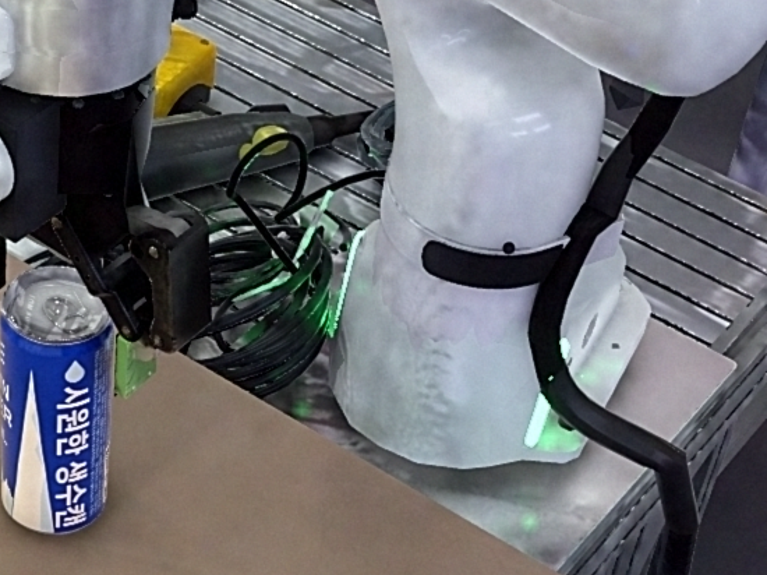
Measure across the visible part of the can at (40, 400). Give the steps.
Actual size ≈ 5.2 cm
Opposite edges: (0, 400), (111, 400)
Apparent size = 111 - 0 = 111 px
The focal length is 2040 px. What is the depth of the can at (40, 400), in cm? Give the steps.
Depth = focal length * actual size / apparent size = 2040 * 5.2 / 111 = 95.6 cm
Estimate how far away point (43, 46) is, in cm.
77.8
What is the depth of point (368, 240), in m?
1.187
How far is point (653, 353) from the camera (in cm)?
130.0
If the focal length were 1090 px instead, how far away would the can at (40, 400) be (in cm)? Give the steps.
Depth = focal length * actual size / apparent size = 1090 * 5.2 / 111 = 51.1 cm
